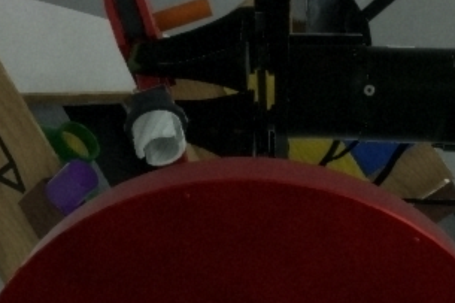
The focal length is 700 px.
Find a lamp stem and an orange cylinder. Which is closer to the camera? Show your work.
Lamp stem: pixel (155, 132), depth ≈ 35.7 cm
Orange cylinder: pixel (202, 5), depth ≈ 45.0 cm
Depths: 35.7 < 45.0
Closer: lamp stem
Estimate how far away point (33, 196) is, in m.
0.404
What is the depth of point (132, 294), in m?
0.100
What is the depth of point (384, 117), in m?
0.397
